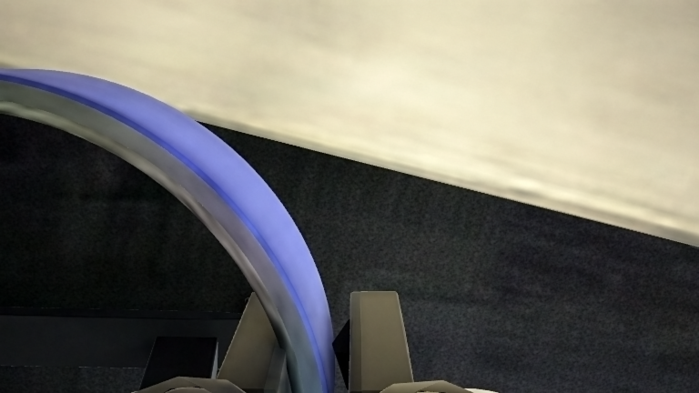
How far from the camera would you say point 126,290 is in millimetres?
1126

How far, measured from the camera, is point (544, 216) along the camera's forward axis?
114.7 cm

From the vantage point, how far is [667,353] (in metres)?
1.239

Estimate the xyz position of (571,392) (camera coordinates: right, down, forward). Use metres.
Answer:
(0.356, 0.315, 1.246)

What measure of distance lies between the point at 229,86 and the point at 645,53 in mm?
95

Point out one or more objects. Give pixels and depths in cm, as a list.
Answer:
- blue tape roll [243,203]: 8.9 cm

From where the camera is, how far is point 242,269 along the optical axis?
87 millimetres

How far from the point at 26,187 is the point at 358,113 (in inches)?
39.21

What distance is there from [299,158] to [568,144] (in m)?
0.914

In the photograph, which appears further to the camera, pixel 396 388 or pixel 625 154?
pixel 625 154

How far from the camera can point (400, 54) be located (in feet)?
0.567

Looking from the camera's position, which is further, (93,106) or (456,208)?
(456,208)

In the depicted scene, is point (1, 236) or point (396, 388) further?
point (1, 236)

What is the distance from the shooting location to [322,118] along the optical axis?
6.92 inches

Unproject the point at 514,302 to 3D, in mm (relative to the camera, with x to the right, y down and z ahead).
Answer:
(253, 162, 1187)

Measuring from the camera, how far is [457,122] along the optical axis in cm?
17.9

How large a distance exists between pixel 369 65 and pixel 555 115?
0.148 ft

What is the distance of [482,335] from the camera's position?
1200 mm
